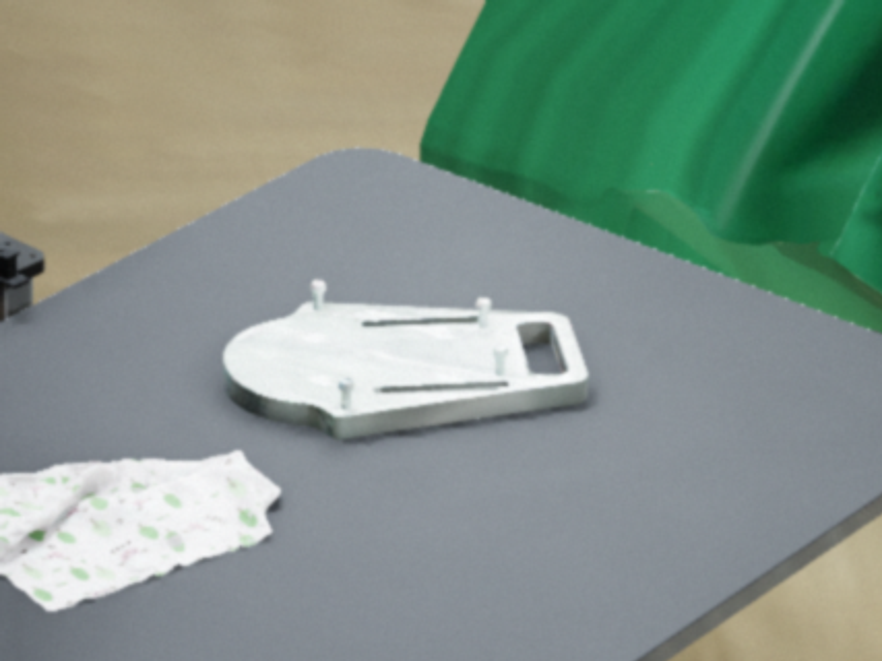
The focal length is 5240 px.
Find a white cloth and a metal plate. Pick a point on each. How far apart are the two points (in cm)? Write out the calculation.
White cloth: at (166, 517), depth ≈ 388.2 cm
Metal plate: at (443, 350), depth ≈ 411.5 cm
Offset across the image ≈ 23.3 cm
Depth offset = 411.5 − 388.2 = 23.3 cm
Distance = √(offset across the image² + depth offset²) = √(23.3² + 23.3²) = 33.0 cm
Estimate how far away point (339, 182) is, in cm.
440.9
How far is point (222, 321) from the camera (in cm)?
418.4
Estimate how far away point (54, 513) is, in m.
3.877
